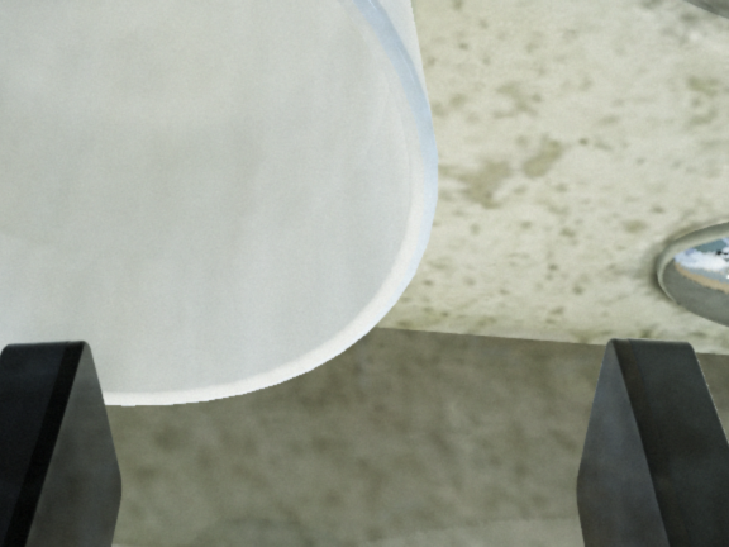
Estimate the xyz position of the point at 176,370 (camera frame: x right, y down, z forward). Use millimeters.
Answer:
(-26, 13, 142)

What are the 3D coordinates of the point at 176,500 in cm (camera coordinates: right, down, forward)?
(-5.0, 6.0, 27.5)

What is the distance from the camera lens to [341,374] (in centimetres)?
30.2

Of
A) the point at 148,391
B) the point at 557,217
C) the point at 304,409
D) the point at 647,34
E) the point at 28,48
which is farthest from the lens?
the point at 304,409

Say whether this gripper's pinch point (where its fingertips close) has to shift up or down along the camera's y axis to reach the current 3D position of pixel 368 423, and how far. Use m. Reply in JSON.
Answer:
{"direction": "down", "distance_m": 0.031}

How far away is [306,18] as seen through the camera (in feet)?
0.57

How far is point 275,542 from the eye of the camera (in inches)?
10.58

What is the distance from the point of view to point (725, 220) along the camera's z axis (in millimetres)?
265

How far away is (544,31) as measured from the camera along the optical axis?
0.22 metres

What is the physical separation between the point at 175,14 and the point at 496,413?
0.16 m

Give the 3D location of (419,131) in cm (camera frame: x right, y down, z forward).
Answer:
(0.5, -1.4, 9.9)

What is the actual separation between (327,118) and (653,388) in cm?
8.2

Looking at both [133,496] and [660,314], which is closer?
[133,496]

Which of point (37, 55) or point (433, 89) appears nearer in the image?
point (37, 55)

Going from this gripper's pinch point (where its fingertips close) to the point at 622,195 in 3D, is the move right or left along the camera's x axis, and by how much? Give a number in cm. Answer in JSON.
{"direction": "right", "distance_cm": 6.6}

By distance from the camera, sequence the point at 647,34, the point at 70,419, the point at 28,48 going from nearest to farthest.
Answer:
the point at 70,419 → the point at 28,48 → the point at 647,34

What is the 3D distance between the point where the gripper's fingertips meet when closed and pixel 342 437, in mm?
195

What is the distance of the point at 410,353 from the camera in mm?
307

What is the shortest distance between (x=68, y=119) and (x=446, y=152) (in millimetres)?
110

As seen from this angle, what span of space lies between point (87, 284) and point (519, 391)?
174 mm

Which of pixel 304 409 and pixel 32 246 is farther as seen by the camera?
pixel 304 409

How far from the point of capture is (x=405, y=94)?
0.10m

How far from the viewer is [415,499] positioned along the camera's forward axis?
27.7 centimetres

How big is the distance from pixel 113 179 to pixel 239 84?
27 mm

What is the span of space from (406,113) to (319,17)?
7.8 cm

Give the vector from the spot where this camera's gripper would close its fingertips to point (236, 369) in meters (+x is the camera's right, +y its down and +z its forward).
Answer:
(-0.015, 0.001, 0.042)

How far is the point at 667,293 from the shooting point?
0.916 ft
